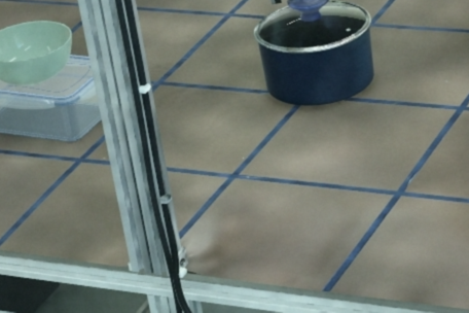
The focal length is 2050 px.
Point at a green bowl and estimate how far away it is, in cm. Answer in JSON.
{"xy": [6, 60], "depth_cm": 300.8}
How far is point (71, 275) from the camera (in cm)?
268.7
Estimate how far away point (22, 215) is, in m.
2.775
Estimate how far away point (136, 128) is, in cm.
250.4
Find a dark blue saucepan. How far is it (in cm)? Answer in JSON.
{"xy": [299, 85], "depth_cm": 293.6}
